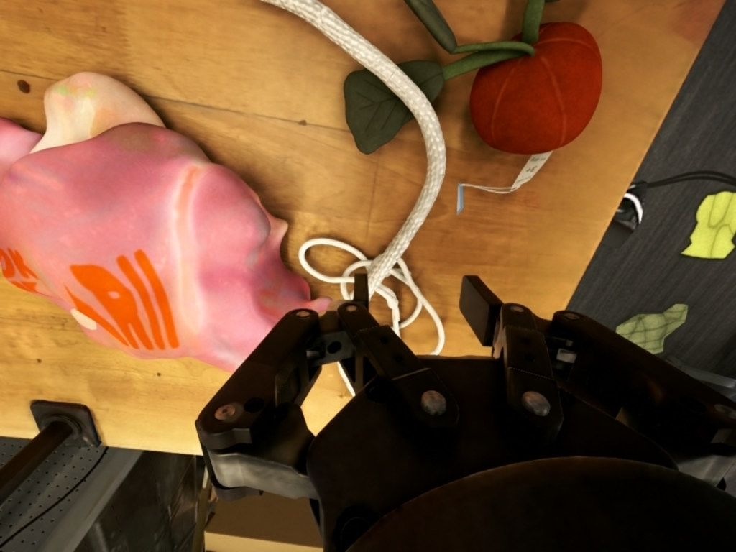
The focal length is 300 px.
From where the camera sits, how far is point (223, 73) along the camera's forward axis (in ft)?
0.782

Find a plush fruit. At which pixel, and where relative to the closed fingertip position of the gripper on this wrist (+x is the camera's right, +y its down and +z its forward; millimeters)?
[527,109], offset (72, -108, 12)

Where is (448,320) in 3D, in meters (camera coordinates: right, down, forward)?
(0.089, 0.050, 0.338)

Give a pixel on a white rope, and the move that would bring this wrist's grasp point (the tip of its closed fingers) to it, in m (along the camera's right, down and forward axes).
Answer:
[334,24], offset (-0.047, -0.166, 0.020)

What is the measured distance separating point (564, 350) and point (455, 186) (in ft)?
0.622

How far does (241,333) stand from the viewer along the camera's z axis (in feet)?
0.848

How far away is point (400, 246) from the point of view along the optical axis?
0.243 m

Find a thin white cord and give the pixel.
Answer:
(392,297)

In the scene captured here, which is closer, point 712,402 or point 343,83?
point 712,402

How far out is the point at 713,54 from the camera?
3.098 ft

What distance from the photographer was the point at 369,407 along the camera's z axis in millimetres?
78

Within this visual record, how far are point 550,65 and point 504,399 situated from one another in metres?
0.196

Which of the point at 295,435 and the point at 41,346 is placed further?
the point at 41,346

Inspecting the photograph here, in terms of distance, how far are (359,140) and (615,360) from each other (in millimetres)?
212

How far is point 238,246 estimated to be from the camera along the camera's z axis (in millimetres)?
223

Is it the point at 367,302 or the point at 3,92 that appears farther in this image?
the point at 3,92

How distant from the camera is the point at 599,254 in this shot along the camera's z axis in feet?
4.048

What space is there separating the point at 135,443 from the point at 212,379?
179 mm

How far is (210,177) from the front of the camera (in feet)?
0.720

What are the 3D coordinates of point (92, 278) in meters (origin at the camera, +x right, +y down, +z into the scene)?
(-0.205, 0.002, 0.225)
